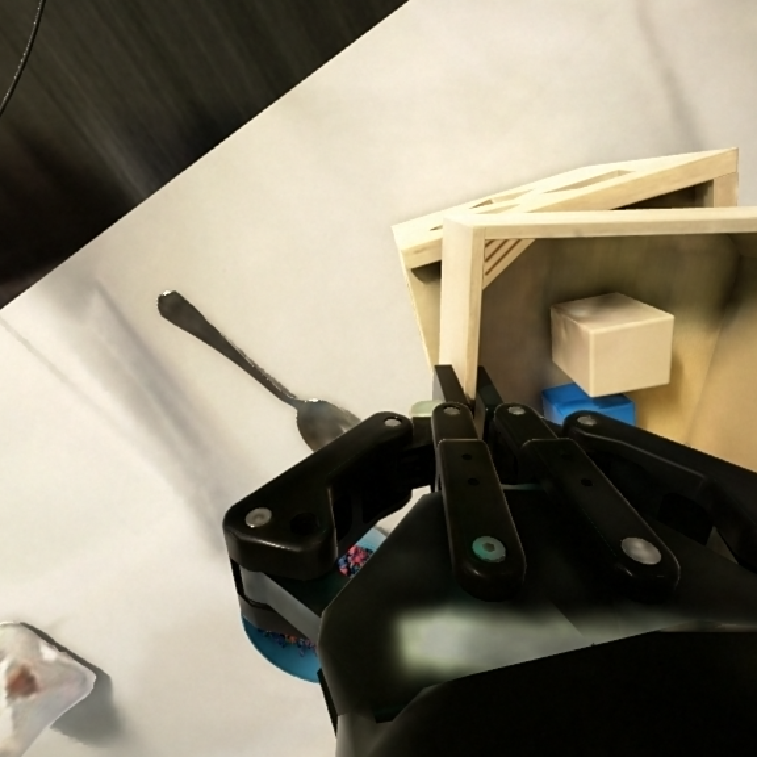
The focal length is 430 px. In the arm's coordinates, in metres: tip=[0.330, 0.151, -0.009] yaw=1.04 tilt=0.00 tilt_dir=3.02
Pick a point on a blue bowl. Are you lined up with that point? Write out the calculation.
Blue bowl: pixel (292, 660)
Where the gripper would land: (444, 357)
Offset right in the picture ≈ -0.121 m
Offset up in the picture ≈ -0.345 m
Picture right, in the arm's axes = (cos(yaw), sin(yaw)) = (cos(1.04), sin(1.04)) = (0.506, 0.862)
Picture up, in the arm's axes = (-sin(yaw), cos(yaw)) = (-0.862, 0.506)
Move = offset right × picture right + offset up × picture up = -0.121 × (0.506, 0.862) + (-0.345) × (-0.862, 0.506) = (0.236, -0.279) m
New position = tip + move = (0.330, 0.151) + (0.236, -0.279) = (0.566, -0.128) m
Distance to move = √(0.236² + (-0.279)²) = 0.365 m
Lined up (within 0.02 m)? 0.365 ≥ 0.02, so no
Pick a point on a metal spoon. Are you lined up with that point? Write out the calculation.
Metal spoon: pixel (179, 310)
Where the gripper would land: (444, 357)
Offset right in the picture ≈ -0.193 m
Offset up in the picture ≈ -0.010 m (measured in the arm's xy plane; from this camera angle, the point appears above the landing spot)
Picture right, in the arm's axes = (cos(yaw), sin(yaw)) = (cos(1.04), sin(1.04)) = (0.506, 0.862)
Picture up, in the arm's axes = (-sin(yaw), cos(yaw)) = (-0.862, 0.506)
Move = offset right × picture right + offset up × picture up = -0.193 × (0.506, 0.862) + (-0.010) × (-0.862, 0.506) = (-0.089, -0.171) m
New position = tip + move = (0.330, 0.151) + (-0.089, -0.171) = (0.241, -0.020) m
Distance to move = √((-0.089)² + (-0.171)²) = 0.193 m
Lined up (within 0.02 m)? 0.193 ≥ 0.02, so no
